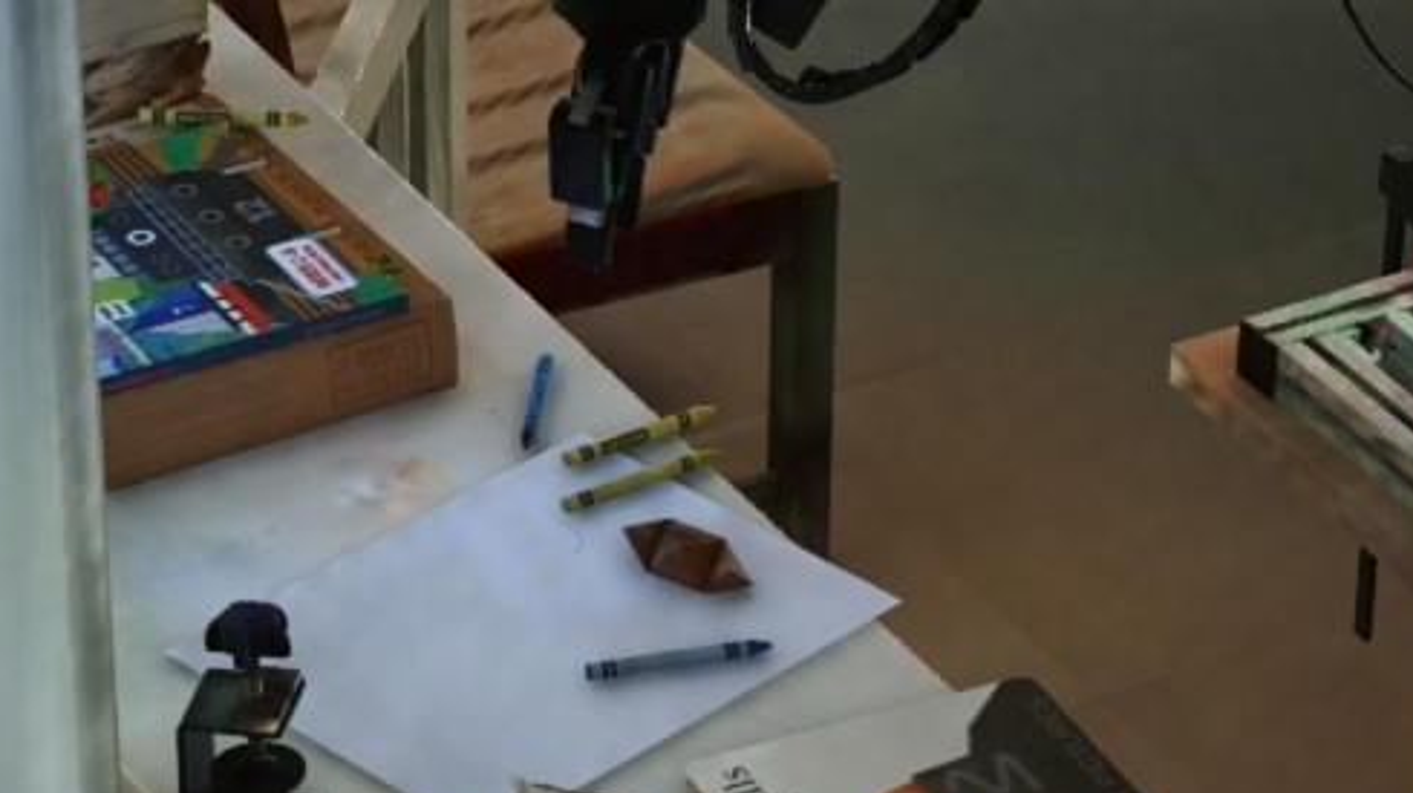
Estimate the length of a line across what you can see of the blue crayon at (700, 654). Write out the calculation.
Actual size ≈ 9.1 cm
Opposite edges: (585, 672), (772, 644)
Size in the image = √((772 - 585)² + (672 - 644)²) = 189 px
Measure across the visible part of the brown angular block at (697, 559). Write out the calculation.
Actual size ≈ 6.7 cm
Opposite edges: (623, 532), (752, 580)
Size in the image = √((752 - 623)² + (580 - 532)²) = 138 px
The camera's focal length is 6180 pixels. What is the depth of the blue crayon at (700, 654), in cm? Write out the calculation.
Depth = focal length · actual size / size in the image = 6180 · 9.1 / 189 = 297.6 cm
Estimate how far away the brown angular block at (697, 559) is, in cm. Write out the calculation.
Depth = focal length · actual size / size in the image = 6180 · 6.7 / 138 = 300.0 cm
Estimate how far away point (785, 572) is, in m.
2.975
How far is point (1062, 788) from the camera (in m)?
2.805
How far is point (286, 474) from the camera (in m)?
3.049
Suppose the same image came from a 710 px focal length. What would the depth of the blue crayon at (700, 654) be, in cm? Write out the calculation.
Depth = focal length · actual size / size in the image = 710 · 9.1 / 189 = 34.2 cm
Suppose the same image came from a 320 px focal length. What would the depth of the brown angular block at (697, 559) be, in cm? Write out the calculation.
Depth = focal length · actual size / size in the image = 320 · 6.7 / 138 = 15.5 cm
